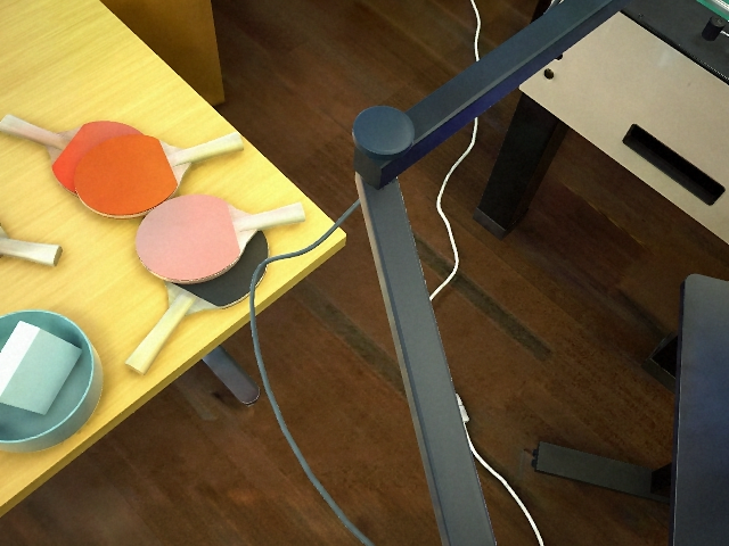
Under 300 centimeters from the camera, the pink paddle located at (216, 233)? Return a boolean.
true
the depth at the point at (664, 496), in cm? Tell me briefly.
About 165.3 centimeters from the camera.
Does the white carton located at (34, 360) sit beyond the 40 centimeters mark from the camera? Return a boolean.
true
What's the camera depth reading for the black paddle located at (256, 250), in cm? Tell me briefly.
106.2 centimeters, roughly.
